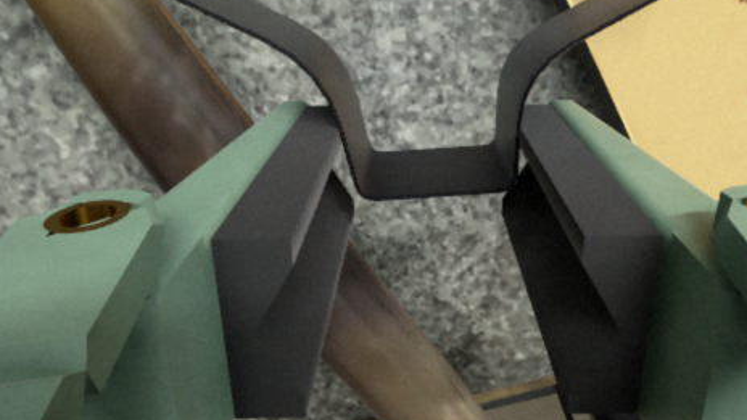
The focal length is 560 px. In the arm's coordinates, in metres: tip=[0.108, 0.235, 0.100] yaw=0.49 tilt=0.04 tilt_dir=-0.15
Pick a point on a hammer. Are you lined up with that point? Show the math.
Hammer: pixel (134, 78)
Where the gripper would land: (415, 69)
Offset right in the picture ~ -0.075 m
Offset up in the picture ~ 0.004 m
Picture right, in the arm's axes = (cos(yaw), sin(yaw)) = (cos(0.49), sin(0.49)) = (0.882, 0.471)
Picture up, in the arm's axes = (-sin(yaw), cos(yaw)) = (-0.471, 0.882)
Move = offset right * picture right + offset up * picture up = -0.075 * (0.882, 0.471) + 0.004 * (-0.471, 0.882) = (-0.068, -0.032) m
New position = tip + move = (0.108, 0.235) + (-0.068, -0.032) = (0.040, 0.203) m
Distance to move = sqrt((-0.068)**2 + (-0.032)**2) = 0.075 m
Lined up (within 0.02 m)? 0.075 >= 0.02, so no
